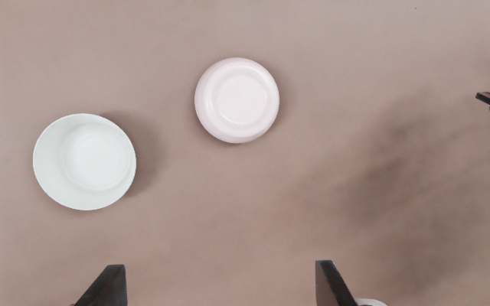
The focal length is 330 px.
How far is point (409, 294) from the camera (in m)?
0.544
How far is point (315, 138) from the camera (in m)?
0.490
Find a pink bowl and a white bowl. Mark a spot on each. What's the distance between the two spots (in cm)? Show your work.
Pink bowl: pixel (234, 91), depth ≈ 41.9 cm
White bowl: pixel (77, 179), depth ≈ 44.8 cm
Difference in the image plane ≈ 24.1 cm
Depth difference = 44.8 - 41.9 = 2.9 cm
Distance = sqrt(difference in the image plane^2 + depth difference^2) = sqrt(24.1^2 + 2.9^2) = 24.3 cm
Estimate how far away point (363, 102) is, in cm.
49.3
